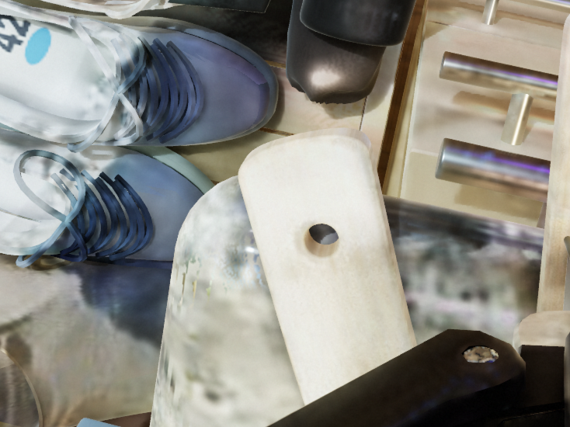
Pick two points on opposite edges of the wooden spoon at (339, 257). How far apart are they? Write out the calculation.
Physical span ≈ 2.7 cm
Edge pixels: (266, 279), (392, 242)
Apparent span = √((392 - 266)² + (279 - 242)²) = 131 px
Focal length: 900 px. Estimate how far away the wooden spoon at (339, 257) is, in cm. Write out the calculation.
Distance = focal length × physical span / apparent span = 900 × 2.7 / 131 = 18.5 cm
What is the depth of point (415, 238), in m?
0.194
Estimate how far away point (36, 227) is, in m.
0.606
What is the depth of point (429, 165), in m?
0.340
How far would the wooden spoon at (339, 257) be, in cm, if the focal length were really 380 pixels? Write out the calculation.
Distance = focal length × physical span / apparent span = 380 × 2.7 / 131 = 7.8 cm
